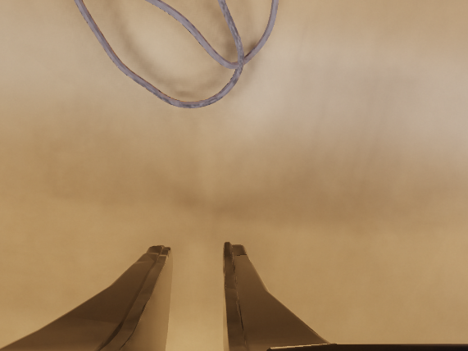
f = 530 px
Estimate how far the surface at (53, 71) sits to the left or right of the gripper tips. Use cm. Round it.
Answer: Left 4 cm.
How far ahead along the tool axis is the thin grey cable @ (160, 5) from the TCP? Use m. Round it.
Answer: Approx. 0.03 m.
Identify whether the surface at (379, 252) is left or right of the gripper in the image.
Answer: Right.
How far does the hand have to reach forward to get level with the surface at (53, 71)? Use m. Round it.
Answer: Approx. 0.04 m.
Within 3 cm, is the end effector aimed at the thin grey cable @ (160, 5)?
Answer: Nope.
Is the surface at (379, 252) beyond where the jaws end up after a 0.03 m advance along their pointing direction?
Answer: Nope.
